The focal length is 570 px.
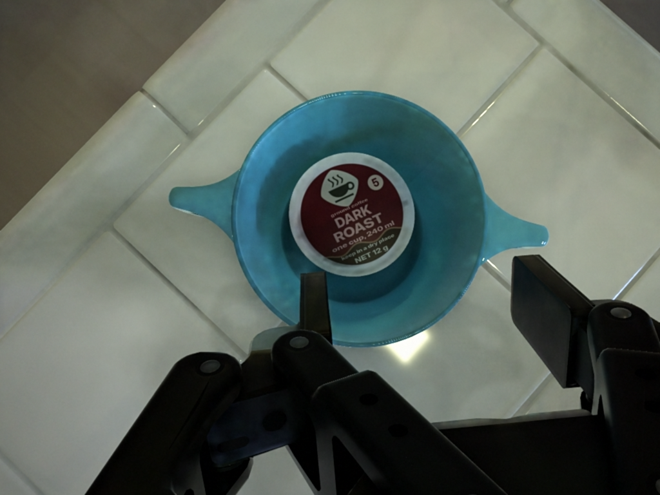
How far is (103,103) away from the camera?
48.43 inches

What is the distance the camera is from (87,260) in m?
0.274

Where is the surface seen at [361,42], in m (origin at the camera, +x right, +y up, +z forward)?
(0.016, 0.103, 0.285)

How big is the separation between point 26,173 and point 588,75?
47.91 inches

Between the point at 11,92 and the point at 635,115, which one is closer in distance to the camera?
the point at 635,115

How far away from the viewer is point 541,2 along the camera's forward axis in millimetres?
287

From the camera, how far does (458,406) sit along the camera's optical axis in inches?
10.65

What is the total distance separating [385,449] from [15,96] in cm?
138.8

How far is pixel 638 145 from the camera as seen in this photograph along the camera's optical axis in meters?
0.283

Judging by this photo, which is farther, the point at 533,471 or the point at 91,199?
the point at 91,199

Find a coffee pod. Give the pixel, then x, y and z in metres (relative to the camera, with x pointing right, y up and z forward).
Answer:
(370, 209), at (0.016, 0.015, 0.225)

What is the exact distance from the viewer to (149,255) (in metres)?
0.275

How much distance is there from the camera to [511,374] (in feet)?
0.893

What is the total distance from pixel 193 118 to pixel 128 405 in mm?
142

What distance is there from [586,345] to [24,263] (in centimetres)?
25.1

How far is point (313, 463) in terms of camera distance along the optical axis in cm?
11.7

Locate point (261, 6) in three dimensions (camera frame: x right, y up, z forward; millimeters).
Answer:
(-35, 121, 284)

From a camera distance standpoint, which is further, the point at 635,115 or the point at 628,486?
the point at 635,115
